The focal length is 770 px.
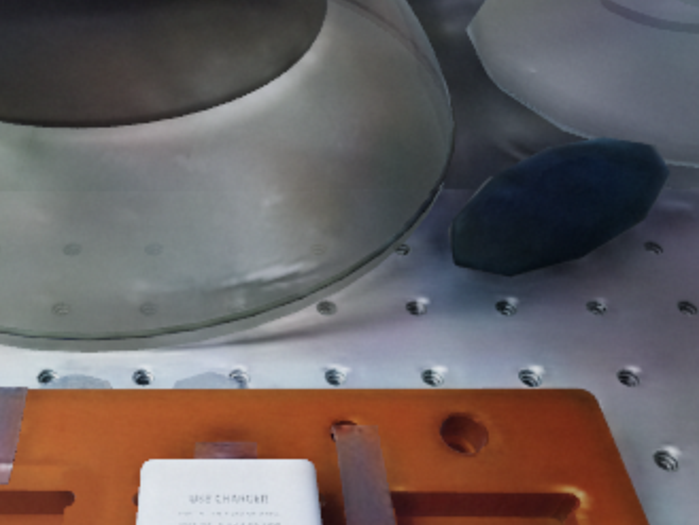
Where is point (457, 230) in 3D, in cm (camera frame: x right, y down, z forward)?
(2.9, -0.9, 23.2)

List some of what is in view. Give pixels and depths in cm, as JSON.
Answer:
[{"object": "translucent disc", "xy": [553, 43], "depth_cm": 30.1}]

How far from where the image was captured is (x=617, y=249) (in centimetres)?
25.0

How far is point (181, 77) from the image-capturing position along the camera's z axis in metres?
0.187

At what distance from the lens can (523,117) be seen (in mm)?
318

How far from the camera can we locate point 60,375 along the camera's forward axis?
0.188m

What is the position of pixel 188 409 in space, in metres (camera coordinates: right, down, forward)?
(-0.036, 0.032, 0.163)

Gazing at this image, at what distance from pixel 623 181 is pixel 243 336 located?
0.123m

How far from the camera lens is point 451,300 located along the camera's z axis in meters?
0.226

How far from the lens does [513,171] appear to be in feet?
0.814

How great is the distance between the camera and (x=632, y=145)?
265 millimetres

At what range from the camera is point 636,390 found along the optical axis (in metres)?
0.211
